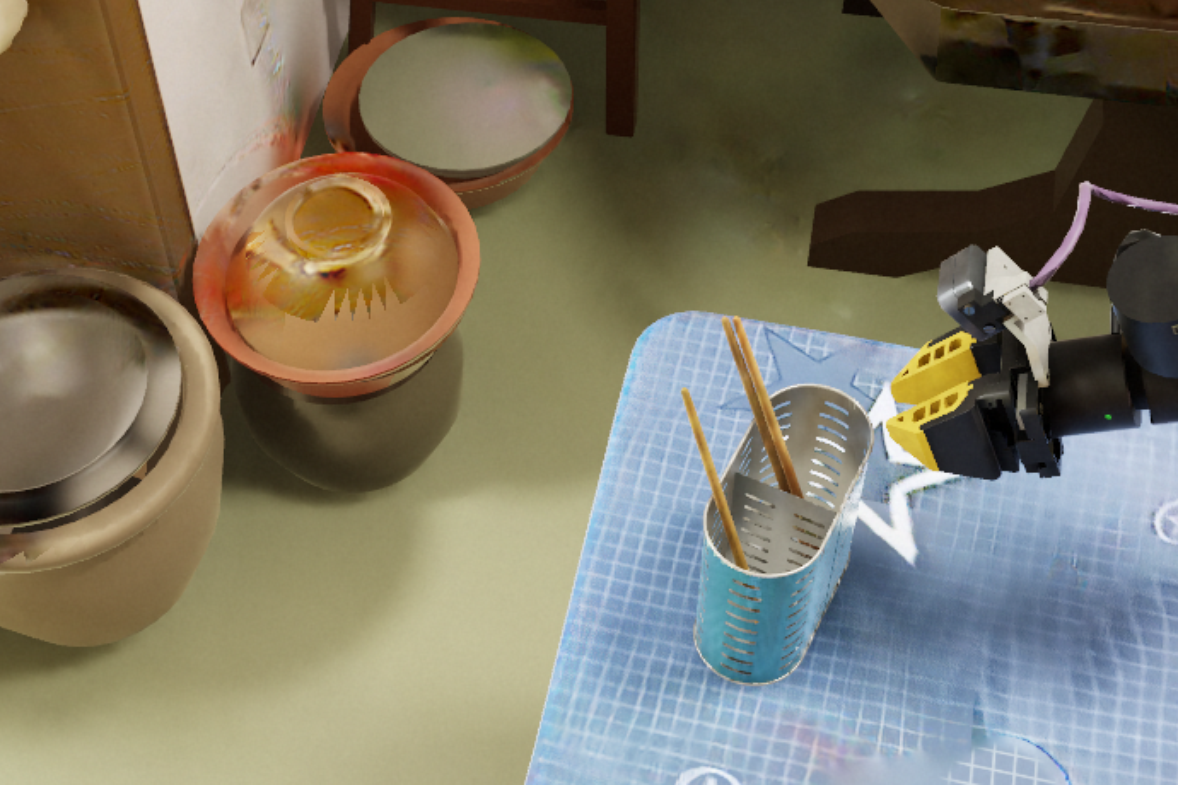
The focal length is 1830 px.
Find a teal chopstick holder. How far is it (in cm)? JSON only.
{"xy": [740, 651], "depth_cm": 124.6}
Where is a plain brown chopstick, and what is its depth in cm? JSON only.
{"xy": [738, 555], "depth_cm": 118.9}
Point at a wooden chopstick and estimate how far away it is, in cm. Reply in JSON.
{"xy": [762, 388], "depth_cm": 116.8}
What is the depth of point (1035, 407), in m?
1.045
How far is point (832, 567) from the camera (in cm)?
121.7
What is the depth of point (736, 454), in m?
1.181
